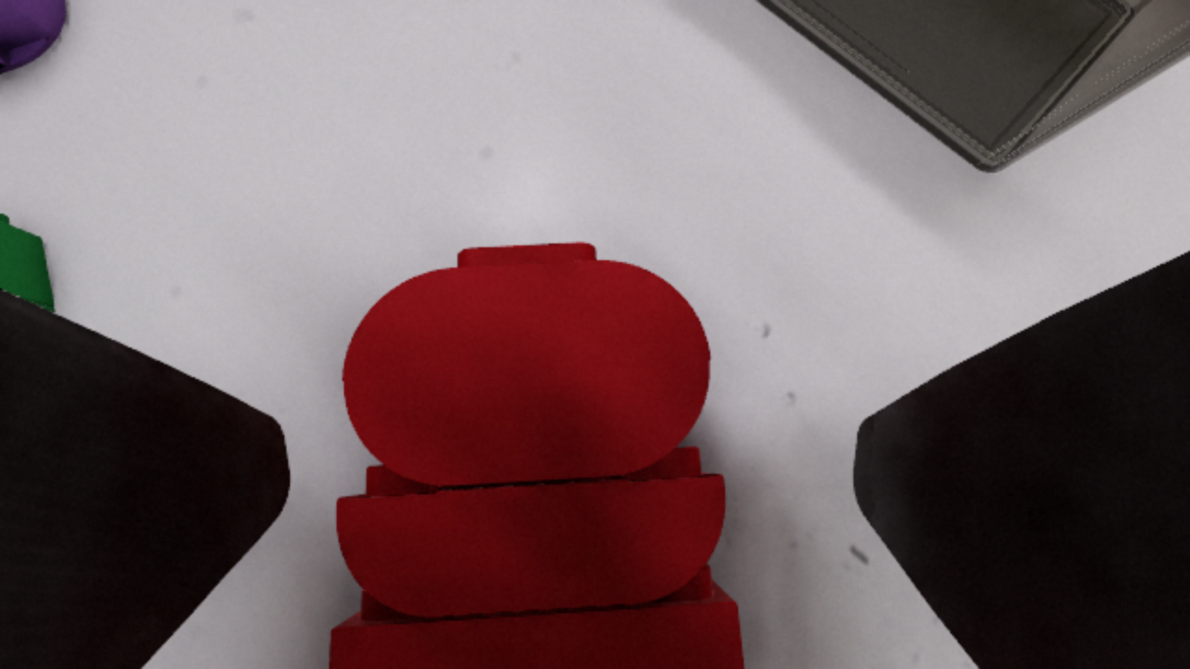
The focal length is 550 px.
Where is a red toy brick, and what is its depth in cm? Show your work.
Location: (398, 554)
Edges: (340, 545), (722, 522)
Size in the image = √((722 - 340)² + (545 - 522)²) = 383 px
Actual size ≈ 6.2 cm
Depth = focal length · actual size / size in the image = 550 · 6.2 / 383 = 8.9 cm
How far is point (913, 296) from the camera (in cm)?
13.2
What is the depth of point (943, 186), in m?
0.139
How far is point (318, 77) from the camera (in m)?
0.145
